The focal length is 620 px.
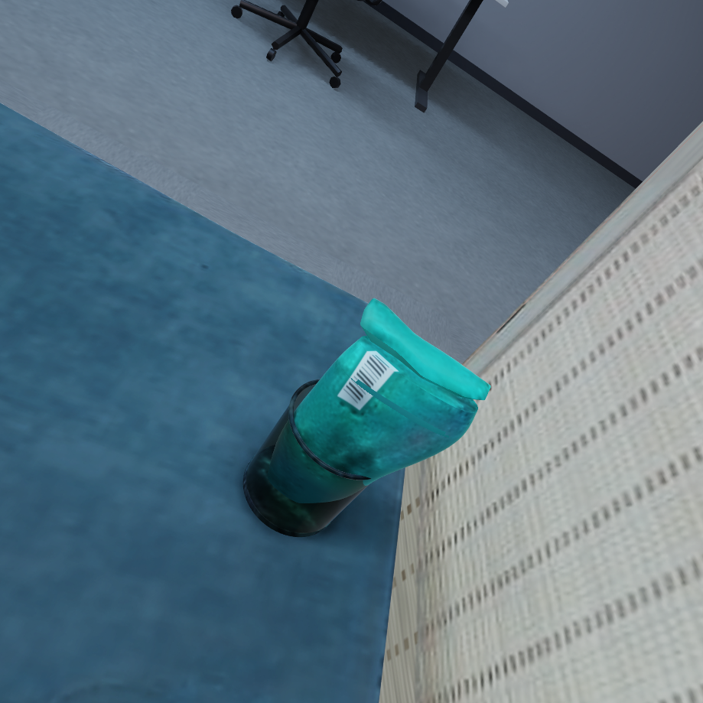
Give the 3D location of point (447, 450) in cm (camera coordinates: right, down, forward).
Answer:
(10.6, 10.9, 66.6)

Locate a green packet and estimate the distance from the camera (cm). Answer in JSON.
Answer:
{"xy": [373, 434], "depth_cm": 40.2}

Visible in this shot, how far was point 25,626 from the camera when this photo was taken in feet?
1.164

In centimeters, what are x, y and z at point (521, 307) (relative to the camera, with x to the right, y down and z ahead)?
(17.5, -4.4, 62.6)

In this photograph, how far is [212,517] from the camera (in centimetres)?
45.5

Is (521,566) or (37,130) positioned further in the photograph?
(37,130)

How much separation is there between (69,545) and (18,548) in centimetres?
2.7

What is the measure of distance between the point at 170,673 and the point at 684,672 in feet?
1.040

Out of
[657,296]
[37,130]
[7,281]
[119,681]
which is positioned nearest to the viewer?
[119,681]

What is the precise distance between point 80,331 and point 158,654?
261 millimetres

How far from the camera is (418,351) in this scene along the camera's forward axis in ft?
1.296

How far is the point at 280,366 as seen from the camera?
59.5 cm

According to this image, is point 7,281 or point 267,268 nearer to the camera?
point 7,281

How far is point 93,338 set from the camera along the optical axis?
51.3 cm

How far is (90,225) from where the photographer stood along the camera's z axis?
0.599 m

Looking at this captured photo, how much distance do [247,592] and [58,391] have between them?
7.92 inches

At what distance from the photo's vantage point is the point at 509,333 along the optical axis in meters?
0.631

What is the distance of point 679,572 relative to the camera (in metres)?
0.386
